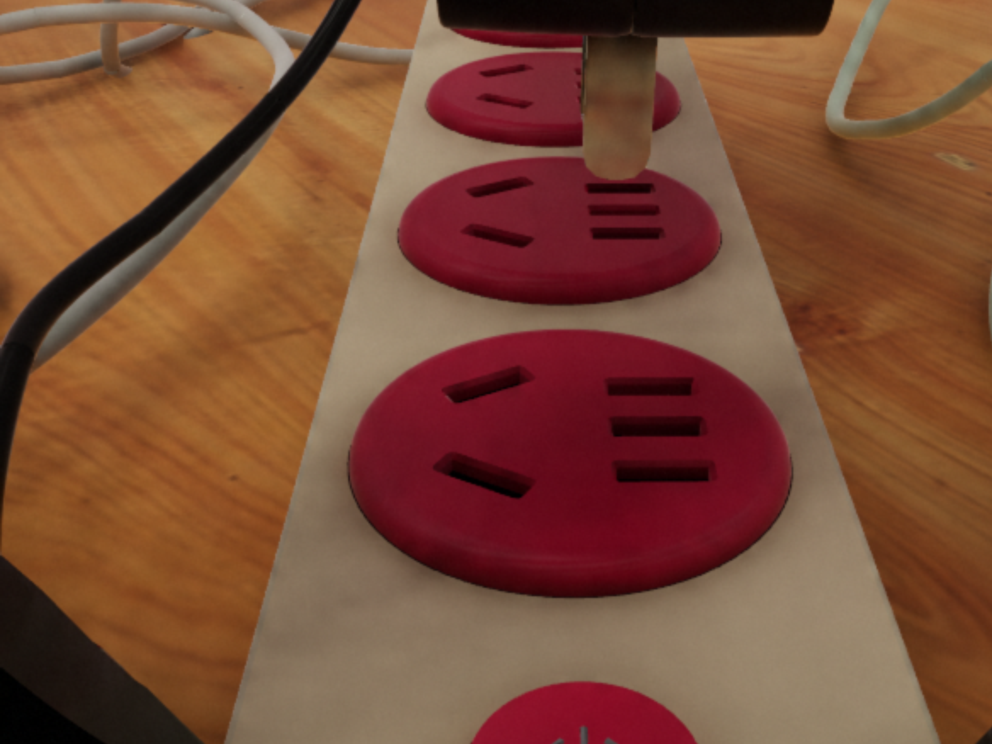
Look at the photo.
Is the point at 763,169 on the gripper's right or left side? right
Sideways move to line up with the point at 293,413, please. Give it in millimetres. left: 37
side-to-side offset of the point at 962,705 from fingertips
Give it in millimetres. right: 37
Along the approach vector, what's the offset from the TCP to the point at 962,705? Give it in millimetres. 20
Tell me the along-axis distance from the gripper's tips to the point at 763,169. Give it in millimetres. 149
